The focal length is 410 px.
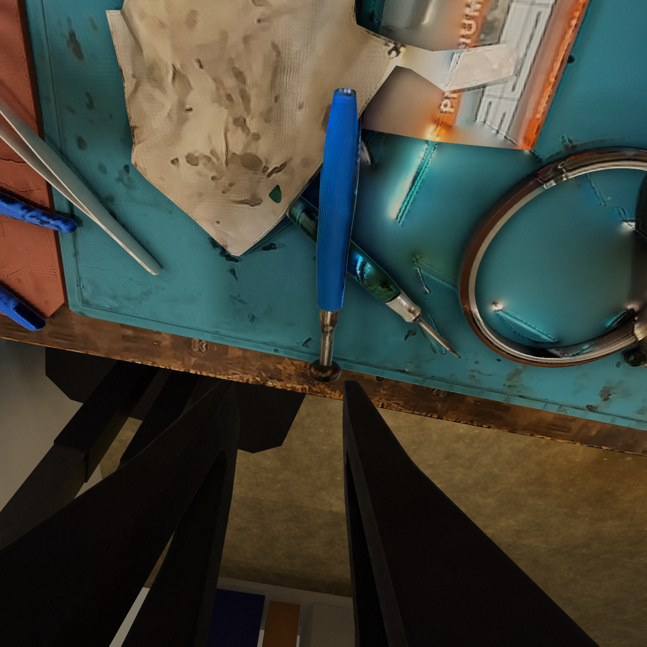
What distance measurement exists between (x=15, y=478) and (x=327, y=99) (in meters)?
1.34

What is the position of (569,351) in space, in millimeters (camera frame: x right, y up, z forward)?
(108, -12, 178)

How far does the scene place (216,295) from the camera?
179mm

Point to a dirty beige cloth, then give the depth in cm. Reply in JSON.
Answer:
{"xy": [245, 63], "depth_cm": 13.1}

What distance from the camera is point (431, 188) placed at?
15.0 centimetres

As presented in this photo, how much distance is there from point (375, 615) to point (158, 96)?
154 mm

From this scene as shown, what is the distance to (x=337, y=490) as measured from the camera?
1557 millimetres

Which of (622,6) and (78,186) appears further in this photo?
(78,186)

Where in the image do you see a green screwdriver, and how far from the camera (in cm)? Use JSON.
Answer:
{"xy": [395, 296], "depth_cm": 16.4}

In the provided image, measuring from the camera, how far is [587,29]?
122mm

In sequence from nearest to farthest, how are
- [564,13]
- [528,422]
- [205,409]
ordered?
[205,409] < [564,13] < [528,422]

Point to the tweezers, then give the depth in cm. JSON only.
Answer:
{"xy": [33, 151], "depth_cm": 13.9}

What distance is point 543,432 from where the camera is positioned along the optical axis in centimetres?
21.6

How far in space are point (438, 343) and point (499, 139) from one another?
0.283 feet

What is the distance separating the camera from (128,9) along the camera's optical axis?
0.385ft

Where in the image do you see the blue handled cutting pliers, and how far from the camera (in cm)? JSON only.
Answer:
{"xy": [16, 213], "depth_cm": 15.5}

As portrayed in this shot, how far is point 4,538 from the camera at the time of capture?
18.58 inches

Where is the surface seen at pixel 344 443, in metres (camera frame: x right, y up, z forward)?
(0.005, -0.026, 0.089)

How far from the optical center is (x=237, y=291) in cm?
17.8

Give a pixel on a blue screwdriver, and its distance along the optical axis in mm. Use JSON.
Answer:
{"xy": [341, 174], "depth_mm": 132}

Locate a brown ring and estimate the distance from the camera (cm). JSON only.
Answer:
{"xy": [477, 238], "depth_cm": 15.0}

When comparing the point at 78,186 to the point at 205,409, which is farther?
the point at 78,186

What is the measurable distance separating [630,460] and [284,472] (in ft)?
3.91
